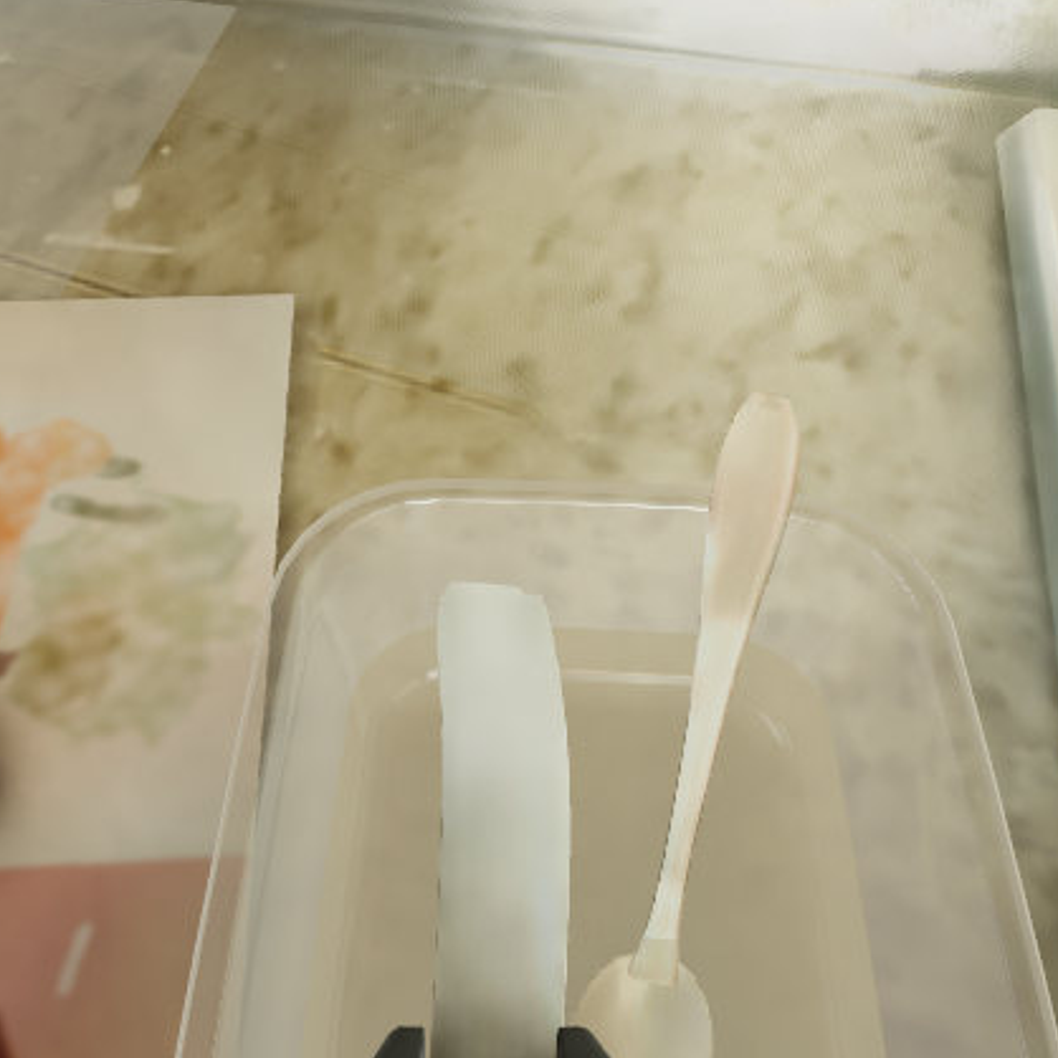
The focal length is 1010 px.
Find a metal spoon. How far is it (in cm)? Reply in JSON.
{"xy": [745, 525], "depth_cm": 16.5}
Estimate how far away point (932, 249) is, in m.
0.284
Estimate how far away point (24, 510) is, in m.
0.230
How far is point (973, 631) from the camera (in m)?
0.217
